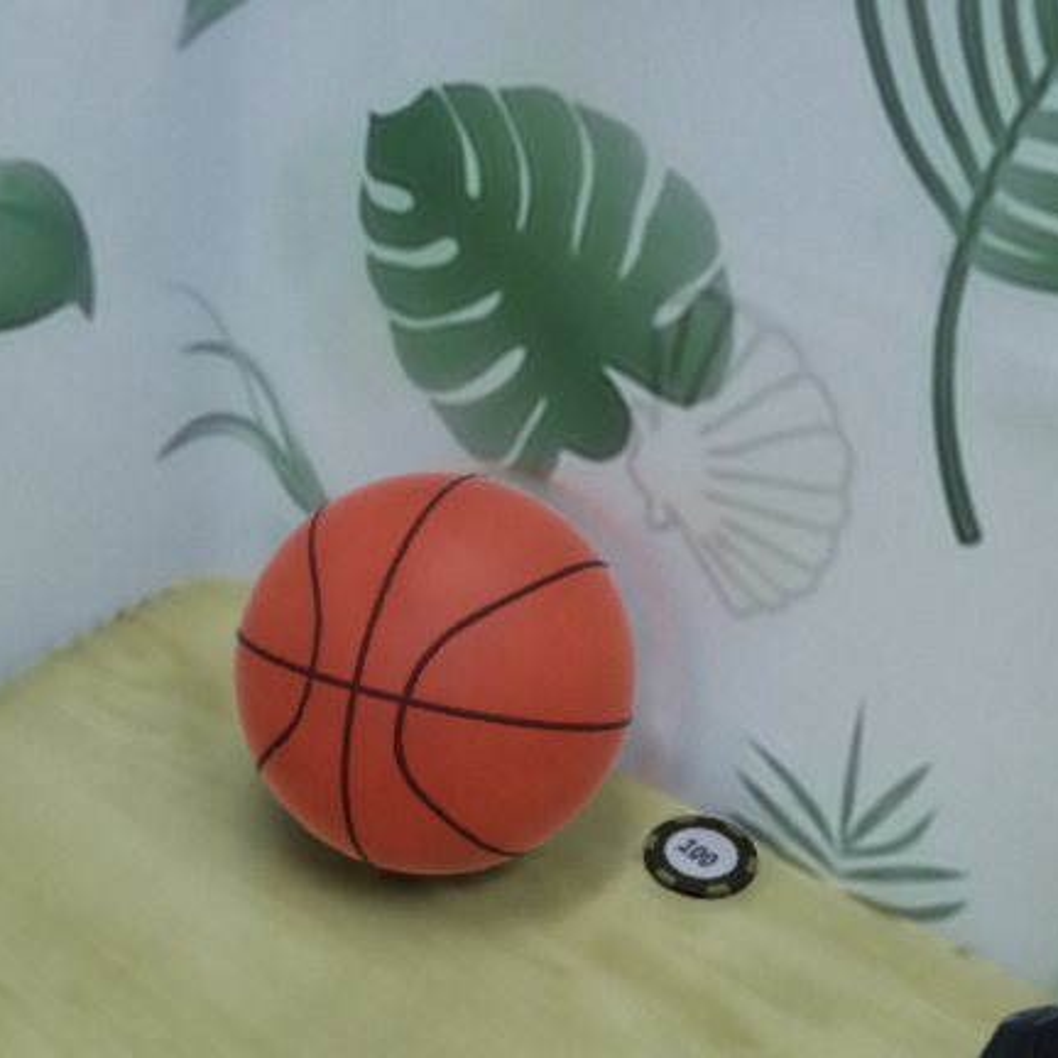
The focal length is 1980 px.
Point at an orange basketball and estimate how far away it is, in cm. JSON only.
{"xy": [405, 645], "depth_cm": 58.4}
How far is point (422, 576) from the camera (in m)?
0.591
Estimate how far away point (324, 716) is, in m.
0.591
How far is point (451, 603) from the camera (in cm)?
58.8
